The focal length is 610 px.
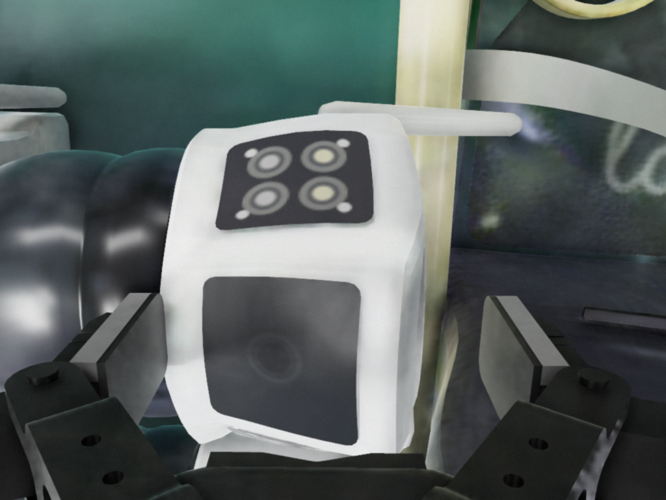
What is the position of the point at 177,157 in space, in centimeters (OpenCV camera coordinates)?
(-4.5, -2.7, 17.7)

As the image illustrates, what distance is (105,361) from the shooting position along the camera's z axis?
0.112 meters

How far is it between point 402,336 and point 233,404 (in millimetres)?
49

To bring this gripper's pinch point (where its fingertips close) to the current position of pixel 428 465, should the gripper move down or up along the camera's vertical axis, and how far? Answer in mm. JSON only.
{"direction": "down", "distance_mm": 57}

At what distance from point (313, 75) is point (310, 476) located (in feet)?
0.742

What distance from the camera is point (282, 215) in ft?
0.488

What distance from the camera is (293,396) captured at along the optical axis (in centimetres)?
14.9

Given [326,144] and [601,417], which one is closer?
[601,417]

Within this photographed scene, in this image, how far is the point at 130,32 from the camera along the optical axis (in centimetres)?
27.4

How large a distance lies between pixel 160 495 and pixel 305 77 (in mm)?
238

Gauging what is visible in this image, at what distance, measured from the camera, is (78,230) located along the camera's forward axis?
0.523 feet

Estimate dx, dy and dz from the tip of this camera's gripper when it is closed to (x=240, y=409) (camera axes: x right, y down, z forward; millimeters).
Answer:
(-21, 22, 2)

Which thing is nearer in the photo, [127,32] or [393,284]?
[393,284]

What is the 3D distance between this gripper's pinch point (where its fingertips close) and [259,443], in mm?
81

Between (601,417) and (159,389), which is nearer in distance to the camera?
(601,417)

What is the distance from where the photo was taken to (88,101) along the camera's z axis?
0.283 meters

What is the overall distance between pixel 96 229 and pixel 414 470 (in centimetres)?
11.0

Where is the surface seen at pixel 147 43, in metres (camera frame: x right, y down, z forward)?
(-0.084, -0.093, 0.275)

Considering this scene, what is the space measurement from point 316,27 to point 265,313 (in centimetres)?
17.2

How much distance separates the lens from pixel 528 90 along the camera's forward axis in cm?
28.0

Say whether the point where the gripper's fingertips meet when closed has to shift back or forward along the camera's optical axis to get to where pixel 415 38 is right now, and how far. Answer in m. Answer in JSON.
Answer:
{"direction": "forward", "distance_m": 0.086}

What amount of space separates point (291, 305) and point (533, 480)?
0.078m

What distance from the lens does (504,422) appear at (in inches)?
3.32

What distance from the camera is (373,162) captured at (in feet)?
0.517

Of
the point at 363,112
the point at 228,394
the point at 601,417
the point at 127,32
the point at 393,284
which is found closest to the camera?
the point at 601,417

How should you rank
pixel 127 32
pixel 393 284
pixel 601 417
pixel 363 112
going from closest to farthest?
pixel 601 417, pixel 393 284, pixel 363 112, pixel 127 32

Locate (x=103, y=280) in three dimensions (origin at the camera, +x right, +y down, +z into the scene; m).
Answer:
(-0.058, 0.008, 0.155)
